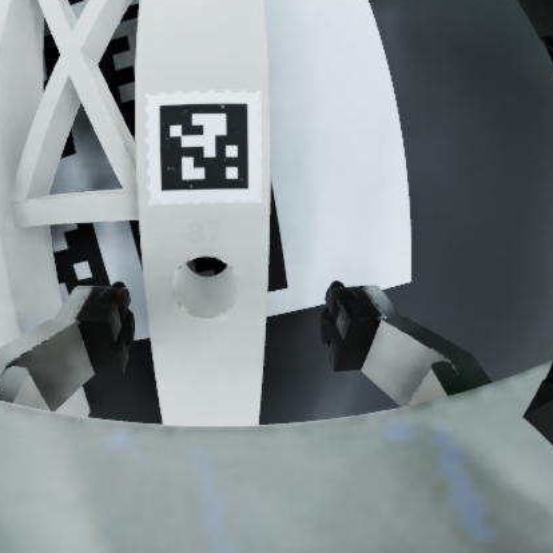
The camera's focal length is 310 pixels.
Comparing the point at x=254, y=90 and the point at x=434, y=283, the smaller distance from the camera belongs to the point at x=254, y=90.
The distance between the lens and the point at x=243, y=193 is 6.7 centimetres.
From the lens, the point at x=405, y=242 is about 11.4 centimetres away.
